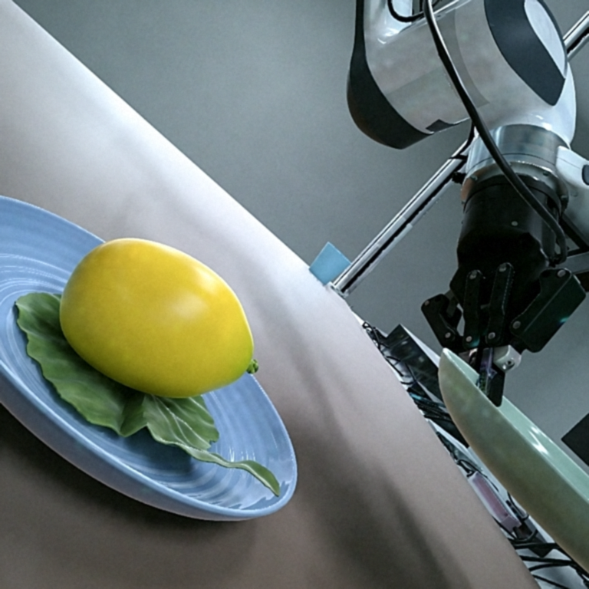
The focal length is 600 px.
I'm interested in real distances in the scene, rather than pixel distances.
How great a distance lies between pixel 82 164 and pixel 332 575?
45.7cm

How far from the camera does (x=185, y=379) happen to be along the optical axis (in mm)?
260

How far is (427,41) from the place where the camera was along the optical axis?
500 millimetres

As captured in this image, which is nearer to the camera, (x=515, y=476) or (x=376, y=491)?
(x=515, y=476)

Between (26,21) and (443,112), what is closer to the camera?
(443,112)

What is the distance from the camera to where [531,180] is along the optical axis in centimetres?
47.6

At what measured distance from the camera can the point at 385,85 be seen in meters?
0.531

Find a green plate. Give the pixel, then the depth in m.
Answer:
(491, 429), 0.283 m

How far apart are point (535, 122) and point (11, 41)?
2.382 feet

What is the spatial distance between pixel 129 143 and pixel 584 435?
46.55 inches

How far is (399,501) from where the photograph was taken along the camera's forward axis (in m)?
0.491

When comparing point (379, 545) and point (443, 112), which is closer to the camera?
point (379, 545)

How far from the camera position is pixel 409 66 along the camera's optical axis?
0.512 m

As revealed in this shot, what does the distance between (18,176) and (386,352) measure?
1029mm

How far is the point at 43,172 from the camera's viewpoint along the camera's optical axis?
0.476 meters

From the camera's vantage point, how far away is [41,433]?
0.190 meters

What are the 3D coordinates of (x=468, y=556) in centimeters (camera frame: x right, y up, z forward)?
(14.9, -22.4, 51.5)

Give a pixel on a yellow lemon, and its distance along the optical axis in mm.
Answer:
(123,299), 245 mm

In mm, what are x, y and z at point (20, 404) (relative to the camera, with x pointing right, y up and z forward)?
(-85, -34, 186)
